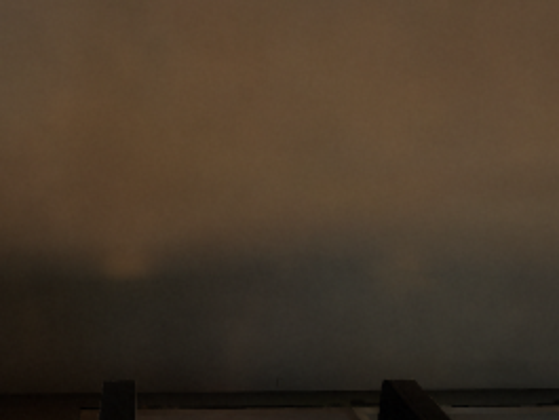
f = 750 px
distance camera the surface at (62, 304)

The surface at (62, 304) sits 71.7 centimeters from the camera.

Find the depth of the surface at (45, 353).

In this image, the depth of the surface at (45, 353) is roughly 72.3 centimeters.

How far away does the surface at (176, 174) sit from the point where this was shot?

Seen from the camera, the surface at (176, 174) lies at a depth of 71.7 centimeters.

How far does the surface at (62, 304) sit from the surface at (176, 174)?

From the surface at (176, 174) to the surface at (62, 304) it is 17.3 centimeters.

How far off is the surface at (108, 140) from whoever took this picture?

The surface at (108, 140) lies at roughly 69.8 centimeters from the camera.

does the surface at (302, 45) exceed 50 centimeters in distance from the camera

Yes.

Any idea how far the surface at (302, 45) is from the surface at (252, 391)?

Going straight from the surface at (302, 45) to the surface at (252, 391) covers 34.8 centimeters.

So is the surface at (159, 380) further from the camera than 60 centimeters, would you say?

Yes.

